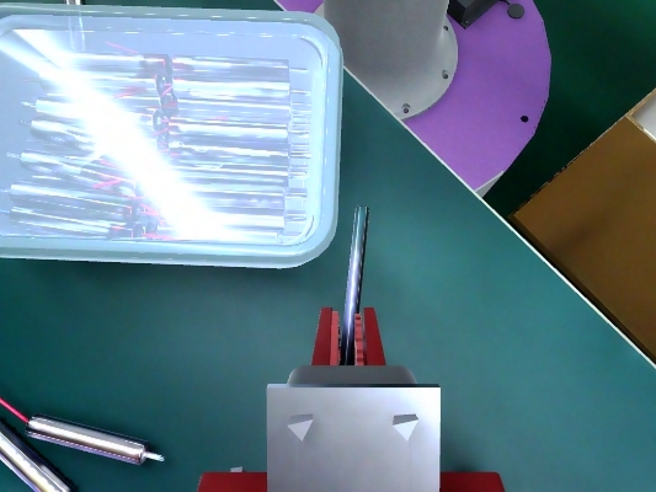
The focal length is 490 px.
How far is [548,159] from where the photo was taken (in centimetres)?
106.4

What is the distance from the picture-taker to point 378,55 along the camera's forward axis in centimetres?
66.2

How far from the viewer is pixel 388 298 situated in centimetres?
26.9

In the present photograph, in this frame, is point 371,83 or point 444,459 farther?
point 371,83

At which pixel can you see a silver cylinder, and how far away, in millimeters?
[35,475], 244 millimeters

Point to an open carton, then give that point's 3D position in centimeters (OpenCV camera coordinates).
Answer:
[585, 219], at (37.6, -3.9, 70.5)

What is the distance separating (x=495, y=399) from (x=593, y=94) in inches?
42.31

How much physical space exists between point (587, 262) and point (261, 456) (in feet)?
2.144

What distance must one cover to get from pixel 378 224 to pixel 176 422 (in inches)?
5.95

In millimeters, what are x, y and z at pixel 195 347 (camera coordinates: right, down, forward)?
(-71, 55, 266)

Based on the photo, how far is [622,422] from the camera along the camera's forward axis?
0.824ft

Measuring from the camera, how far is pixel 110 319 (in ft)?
0.889

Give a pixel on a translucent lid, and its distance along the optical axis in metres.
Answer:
(102,85), 0.236 metres

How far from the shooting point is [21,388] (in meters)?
0.264

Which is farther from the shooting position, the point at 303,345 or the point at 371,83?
the point at 371,83

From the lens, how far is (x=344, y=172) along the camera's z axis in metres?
0.286

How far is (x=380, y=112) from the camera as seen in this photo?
0.294 m

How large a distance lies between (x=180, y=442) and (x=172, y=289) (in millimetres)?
80

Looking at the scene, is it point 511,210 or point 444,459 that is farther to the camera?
point 511,210

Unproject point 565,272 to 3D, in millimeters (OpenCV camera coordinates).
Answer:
(493, 55, 1001)
